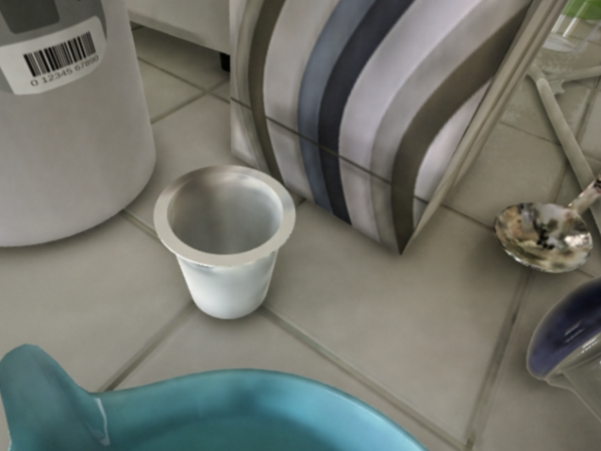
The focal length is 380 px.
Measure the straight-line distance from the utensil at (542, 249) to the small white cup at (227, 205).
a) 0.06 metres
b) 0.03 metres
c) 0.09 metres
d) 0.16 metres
d
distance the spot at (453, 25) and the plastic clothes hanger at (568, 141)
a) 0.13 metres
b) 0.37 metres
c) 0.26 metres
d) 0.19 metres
d
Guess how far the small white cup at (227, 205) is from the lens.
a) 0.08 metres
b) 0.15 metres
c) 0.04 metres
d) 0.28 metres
b
